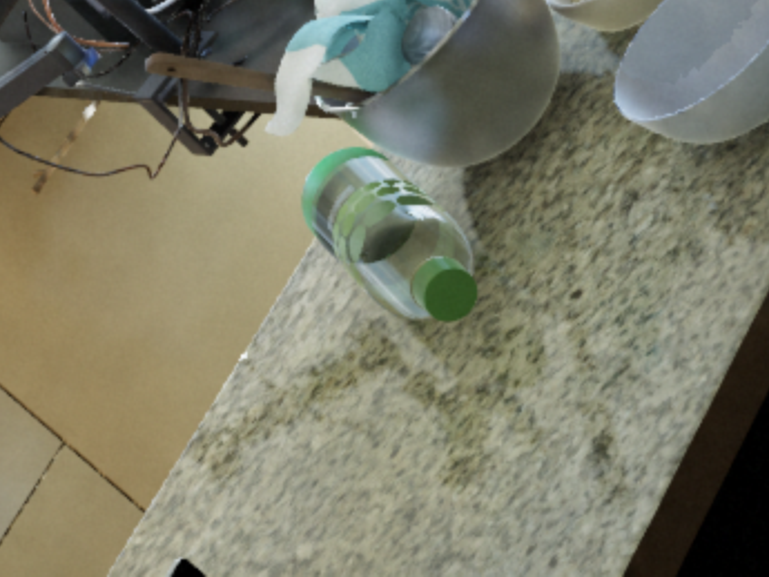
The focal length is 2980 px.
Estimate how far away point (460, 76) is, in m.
2.23
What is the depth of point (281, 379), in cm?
231.6
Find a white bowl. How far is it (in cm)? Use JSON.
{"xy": [716, 36], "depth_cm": 215.1}
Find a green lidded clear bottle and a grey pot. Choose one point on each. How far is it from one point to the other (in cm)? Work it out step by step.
Green lidded clear bottle: at (373, 232), depth: about 218.2 cm
Grey pot: at (455, 87), depth: about 223.6 cm
Offset across the image: about 12.2 cm
Depth offset = 223.6 - 218.2 = 5.4 cm
Distance = sqrt(offset across the image^2 + depth offset^2) = sqrt(12.2^2 + 5.4^2) = 13.3 cm
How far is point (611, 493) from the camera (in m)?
1.88
